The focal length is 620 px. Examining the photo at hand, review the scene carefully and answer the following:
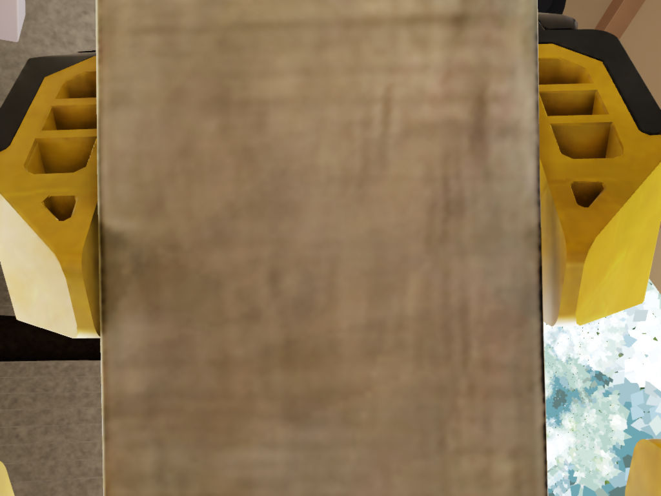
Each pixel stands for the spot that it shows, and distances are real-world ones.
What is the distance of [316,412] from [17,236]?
0.057 meters

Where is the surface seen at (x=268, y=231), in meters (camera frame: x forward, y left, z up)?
(0.096, 0.010, 0.003)

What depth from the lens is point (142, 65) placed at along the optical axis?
0.097 meters

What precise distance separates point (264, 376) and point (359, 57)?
0.169 ft

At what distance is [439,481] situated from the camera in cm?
9.5

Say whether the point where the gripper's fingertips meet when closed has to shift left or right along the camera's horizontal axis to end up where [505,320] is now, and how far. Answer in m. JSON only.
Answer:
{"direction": "right", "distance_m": 0.029}

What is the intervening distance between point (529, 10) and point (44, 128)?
8.8cm

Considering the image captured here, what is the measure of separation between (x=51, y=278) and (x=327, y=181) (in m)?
0.046

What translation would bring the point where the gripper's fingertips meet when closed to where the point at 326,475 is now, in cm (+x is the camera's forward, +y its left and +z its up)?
(0.2, -0.2, -0.1)

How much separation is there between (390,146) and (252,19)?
0.030 metres

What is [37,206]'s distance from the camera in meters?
0.099

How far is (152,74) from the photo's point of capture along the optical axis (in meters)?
0.097

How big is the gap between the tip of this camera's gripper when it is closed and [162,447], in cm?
2.4

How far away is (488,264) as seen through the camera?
0.314 ft

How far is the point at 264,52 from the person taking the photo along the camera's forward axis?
0.317 ft

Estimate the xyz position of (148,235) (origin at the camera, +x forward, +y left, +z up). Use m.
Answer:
(0.097, 0.028, 0.002)

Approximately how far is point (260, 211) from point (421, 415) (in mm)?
40

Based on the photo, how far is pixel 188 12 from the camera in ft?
0.318

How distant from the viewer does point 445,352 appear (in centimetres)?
9.5

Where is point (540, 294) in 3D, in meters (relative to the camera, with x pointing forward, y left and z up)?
(0.096, -0.033, -0.007)

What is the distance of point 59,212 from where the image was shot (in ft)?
0.335
